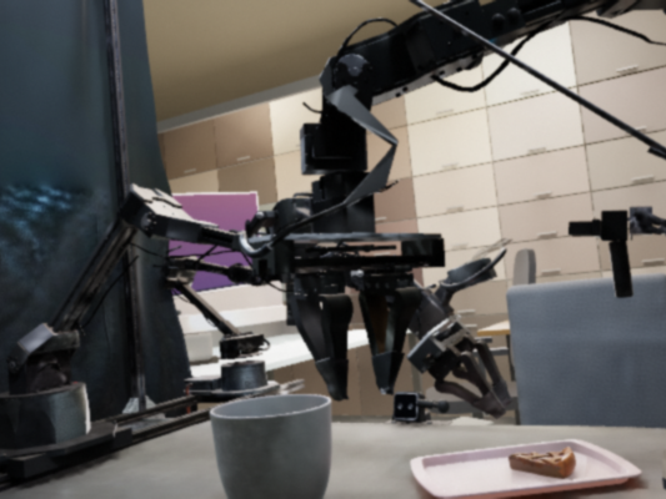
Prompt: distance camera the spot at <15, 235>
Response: 116.8 cm

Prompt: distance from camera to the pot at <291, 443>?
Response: 56.1 cm

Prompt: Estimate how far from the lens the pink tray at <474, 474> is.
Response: 67.6 cm

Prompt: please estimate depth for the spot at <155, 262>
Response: 151.7 cm

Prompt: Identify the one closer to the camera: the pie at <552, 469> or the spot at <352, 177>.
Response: the spot at <352, 177>

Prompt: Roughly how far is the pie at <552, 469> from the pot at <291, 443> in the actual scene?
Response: 28.4 cm

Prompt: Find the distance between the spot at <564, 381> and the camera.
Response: 162.7 cm

